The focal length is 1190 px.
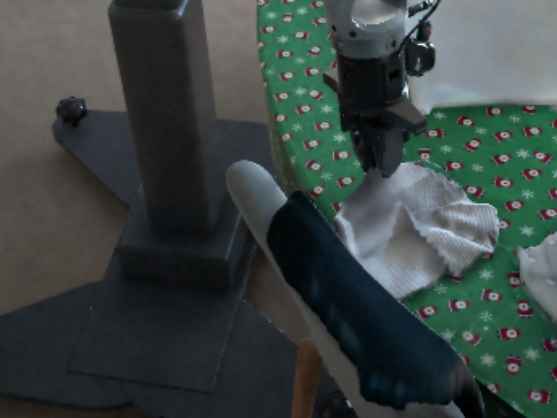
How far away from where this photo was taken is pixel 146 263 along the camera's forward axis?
2.128 m

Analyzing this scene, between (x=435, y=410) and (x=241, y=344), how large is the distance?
104.4cm

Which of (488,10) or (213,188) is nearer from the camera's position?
(488,10)

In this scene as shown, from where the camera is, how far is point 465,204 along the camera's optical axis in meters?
1.301

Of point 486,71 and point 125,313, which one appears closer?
point 486,71

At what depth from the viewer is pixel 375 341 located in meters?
1.053

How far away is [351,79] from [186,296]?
1.009m

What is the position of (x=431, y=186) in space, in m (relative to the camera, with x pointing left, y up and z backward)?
(-0.167, 0.025, -1.299)

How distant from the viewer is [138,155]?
200.0cm

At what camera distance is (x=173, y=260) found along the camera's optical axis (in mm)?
2104

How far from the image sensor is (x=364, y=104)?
1201 mm

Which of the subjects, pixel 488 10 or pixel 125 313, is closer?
pixel 488 10

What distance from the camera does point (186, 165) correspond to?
6.528 feet

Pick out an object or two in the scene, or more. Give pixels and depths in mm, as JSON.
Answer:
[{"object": "dark garment", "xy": [315, 263], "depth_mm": 1115}]

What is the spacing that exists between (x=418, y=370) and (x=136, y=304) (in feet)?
3.780

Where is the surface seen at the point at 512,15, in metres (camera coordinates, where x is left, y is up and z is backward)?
(-0.299, 0.247, -1.520)

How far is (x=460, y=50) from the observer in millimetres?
1479

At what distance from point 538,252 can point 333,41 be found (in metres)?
0.305
